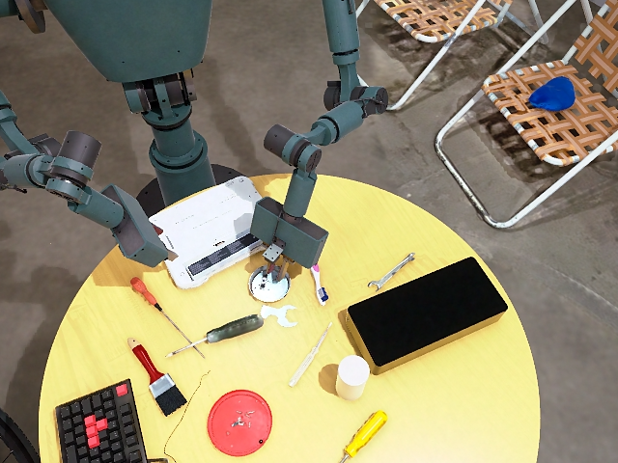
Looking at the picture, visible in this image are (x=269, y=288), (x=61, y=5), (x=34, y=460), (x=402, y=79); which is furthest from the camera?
(x=402, y=79)

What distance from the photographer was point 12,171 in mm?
907

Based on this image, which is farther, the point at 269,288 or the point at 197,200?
the point at 197,200

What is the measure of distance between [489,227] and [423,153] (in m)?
0.440

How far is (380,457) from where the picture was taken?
973 mm

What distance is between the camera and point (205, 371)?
3.461 feet

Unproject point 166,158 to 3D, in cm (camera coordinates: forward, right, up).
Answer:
(142.3, -37.7, 19.3)

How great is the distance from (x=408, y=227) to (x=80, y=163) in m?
0.728

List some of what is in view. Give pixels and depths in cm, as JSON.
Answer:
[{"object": "black case", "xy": [433, 312], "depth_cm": 106.1}, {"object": "clear handled tester screwdriver", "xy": [298, 373], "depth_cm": 104.2}, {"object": "green handled screwdriver", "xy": [236, 328], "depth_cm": 107.2}]

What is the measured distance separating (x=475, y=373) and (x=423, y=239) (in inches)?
12.52

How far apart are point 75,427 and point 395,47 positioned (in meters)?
2.353

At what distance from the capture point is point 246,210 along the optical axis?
4.037 ft

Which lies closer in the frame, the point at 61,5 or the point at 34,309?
the point at 61,5

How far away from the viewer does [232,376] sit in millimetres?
1050

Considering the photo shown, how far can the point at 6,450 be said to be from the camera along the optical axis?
5.489 ft

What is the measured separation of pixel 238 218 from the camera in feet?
3.999

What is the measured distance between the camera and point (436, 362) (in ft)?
3.514

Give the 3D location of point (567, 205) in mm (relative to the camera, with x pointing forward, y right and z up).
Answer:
(2208, 1061, 105)
